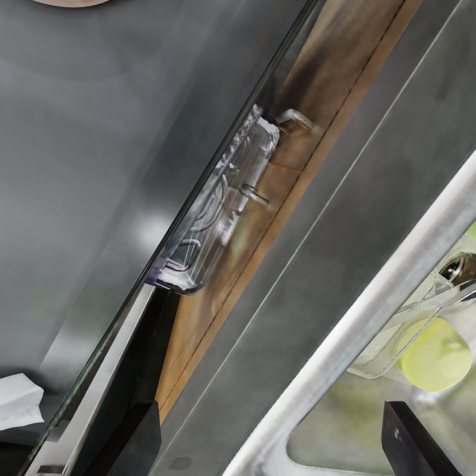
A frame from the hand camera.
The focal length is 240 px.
For the knife at [466, 287], what's the left/right correction for the gripper?
24.9 cm right

Guess how far the knife at [466, 287] is from the lens.
Roughly 30.7 cm

